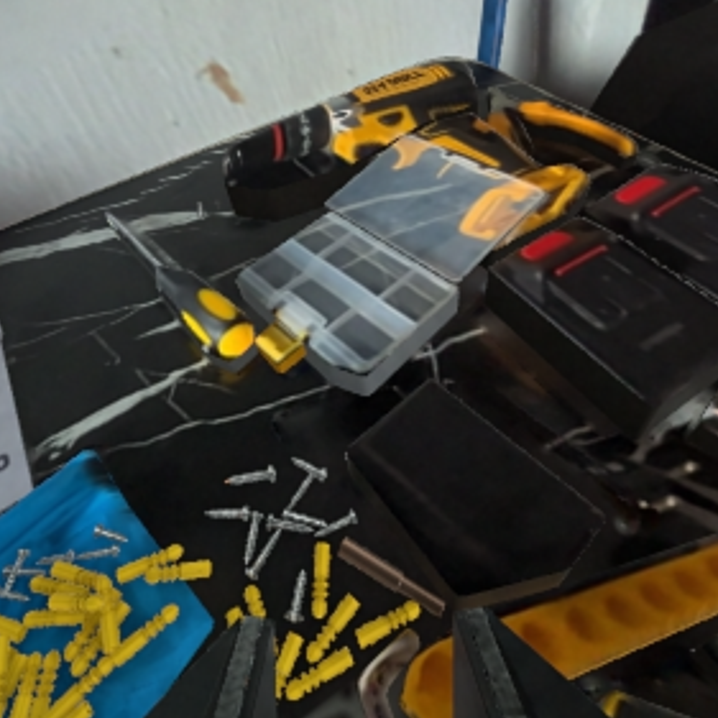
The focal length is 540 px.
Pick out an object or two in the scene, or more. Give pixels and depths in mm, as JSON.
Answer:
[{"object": "black charger", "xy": [476, 479], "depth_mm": 206}, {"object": "clear plastic organizer box", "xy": [313, 305], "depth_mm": 263}, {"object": "black battery pack", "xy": [698, 226], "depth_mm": 252}]

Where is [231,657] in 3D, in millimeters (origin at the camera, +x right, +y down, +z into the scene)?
(-18, 39, 84)

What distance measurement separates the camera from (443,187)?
11.40 inches

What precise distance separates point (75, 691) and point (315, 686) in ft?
0.251

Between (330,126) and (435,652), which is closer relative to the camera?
(435,652)

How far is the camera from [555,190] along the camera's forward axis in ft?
0.940

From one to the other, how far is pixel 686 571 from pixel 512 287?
11.8 cm

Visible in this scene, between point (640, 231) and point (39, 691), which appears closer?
point (39, 691)

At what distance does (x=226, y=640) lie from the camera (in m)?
0.085

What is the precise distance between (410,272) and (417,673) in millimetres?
161

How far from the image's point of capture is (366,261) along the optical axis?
276 millimetres

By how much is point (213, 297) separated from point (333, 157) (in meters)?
0.113

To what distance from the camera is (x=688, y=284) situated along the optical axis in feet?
0.775

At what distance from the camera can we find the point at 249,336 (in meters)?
0.262

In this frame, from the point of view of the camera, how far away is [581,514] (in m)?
0.197

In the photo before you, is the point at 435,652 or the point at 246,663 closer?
the point at 246,663

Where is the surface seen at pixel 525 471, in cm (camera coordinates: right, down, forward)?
(5.9, 3.5, 20.6)

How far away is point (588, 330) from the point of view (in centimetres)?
22.8
